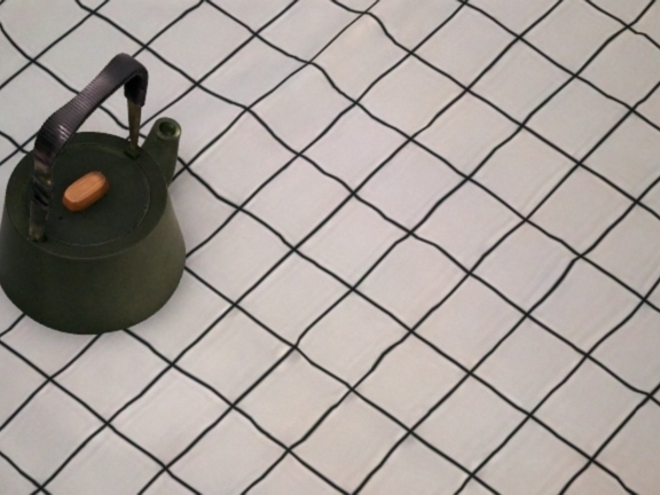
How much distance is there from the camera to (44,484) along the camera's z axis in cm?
126.9

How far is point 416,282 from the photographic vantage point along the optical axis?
1.347 m

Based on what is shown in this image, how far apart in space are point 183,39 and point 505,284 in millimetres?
232

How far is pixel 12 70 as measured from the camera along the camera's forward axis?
1.420m

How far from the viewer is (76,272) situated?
4.229 feet

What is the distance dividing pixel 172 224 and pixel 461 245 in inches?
6.01

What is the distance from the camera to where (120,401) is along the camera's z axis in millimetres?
1298

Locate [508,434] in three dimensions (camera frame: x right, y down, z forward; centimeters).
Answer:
(8.7, 9.2, 129.6)

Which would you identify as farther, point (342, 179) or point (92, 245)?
point (342, 179)

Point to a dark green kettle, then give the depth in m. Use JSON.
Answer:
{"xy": [69, 282], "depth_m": 1.295}

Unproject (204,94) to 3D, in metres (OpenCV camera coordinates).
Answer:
(-0.067, -0.082, 1.414)

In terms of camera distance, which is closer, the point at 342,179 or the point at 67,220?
the point at 67,220

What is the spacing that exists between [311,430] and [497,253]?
145mm

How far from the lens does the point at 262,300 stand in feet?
4.388

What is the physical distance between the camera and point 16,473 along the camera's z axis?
4.170ft

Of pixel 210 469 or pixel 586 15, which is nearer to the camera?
pixel 210 469

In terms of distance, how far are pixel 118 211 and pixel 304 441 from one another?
0.146 meters

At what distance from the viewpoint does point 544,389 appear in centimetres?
131.2
